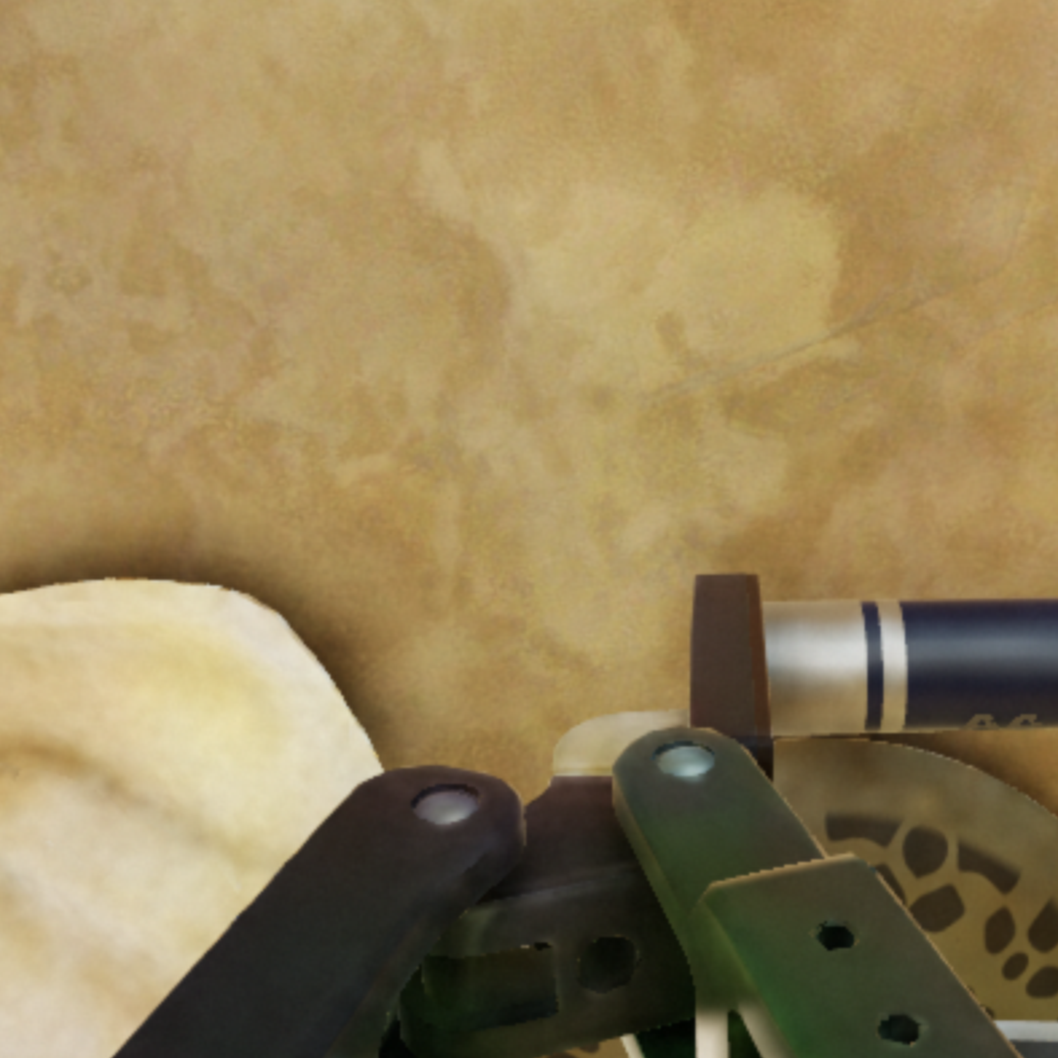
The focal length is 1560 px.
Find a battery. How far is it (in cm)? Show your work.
Position in the image: (1000, 640)
Opposite edges: (991, 598), (994, 729)
Size in pixels = sqrt((994 - 991)^2 + (729 - 598)^2) = 131 px
Actual size: about 1.4 cm
Distance = focal length * actual size / size in pixels = 1560 * 1.4 / 131 = 16.7 cm
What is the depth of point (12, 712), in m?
0.191
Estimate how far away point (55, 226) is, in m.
0.183
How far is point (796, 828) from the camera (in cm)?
11.4
